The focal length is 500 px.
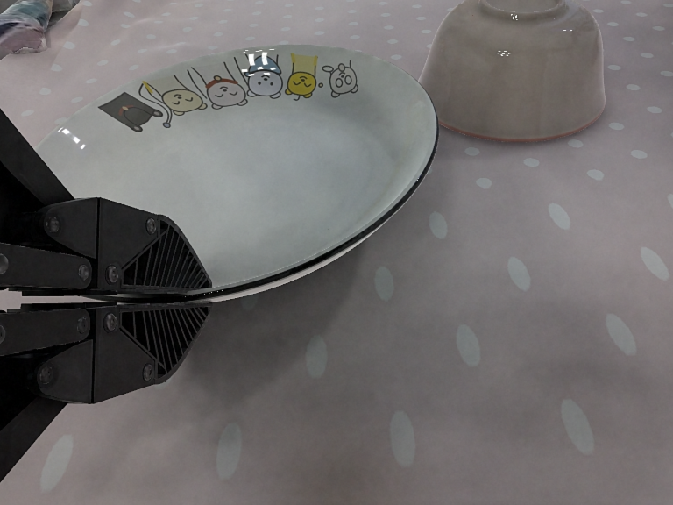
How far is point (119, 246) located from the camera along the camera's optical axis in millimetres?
138

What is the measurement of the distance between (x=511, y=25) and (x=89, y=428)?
290 mm

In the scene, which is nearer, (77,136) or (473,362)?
(473,362)

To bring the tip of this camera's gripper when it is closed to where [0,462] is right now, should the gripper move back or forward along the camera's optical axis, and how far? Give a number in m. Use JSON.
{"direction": "back", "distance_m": 0.094}

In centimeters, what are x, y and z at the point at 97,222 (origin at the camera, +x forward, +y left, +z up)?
(13.0, 6.1, 0.8)

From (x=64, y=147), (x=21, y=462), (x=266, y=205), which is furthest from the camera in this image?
(x=64, y=147)

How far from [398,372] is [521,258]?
86 mm

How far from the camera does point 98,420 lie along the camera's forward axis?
0.192 metres

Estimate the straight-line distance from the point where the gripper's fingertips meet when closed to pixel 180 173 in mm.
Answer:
104

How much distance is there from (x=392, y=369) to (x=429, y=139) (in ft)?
0.336

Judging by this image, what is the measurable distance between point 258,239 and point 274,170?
0.176 feet

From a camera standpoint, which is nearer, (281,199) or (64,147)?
(281,199)

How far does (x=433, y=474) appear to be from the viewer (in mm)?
166

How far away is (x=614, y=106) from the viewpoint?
320 millimetres

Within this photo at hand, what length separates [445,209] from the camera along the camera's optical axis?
261 mm

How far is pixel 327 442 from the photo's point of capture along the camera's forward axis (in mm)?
178

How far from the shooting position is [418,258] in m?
0.238

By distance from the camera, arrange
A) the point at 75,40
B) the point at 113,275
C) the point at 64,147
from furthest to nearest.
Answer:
the point at 75,40 > the point at 64,147 > the point at 113,275

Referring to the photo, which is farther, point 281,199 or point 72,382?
point 281,199

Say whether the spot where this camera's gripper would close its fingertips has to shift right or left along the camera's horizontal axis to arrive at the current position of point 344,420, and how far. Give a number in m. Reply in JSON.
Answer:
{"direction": "right", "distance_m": 0.064}

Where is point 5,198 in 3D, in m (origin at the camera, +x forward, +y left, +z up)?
(0.113, 0.073, 0.012)

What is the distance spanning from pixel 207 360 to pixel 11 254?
11.5cm

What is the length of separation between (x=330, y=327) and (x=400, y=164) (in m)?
0.087

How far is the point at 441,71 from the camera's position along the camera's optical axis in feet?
1.016

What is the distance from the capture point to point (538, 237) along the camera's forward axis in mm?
241

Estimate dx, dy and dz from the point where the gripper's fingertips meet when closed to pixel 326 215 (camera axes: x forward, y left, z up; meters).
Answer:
(0.037, -0.056, 0.036)

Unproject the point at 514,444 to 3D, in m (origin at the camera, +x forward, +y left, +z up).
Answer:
(0.171, -0.062, -0.067)
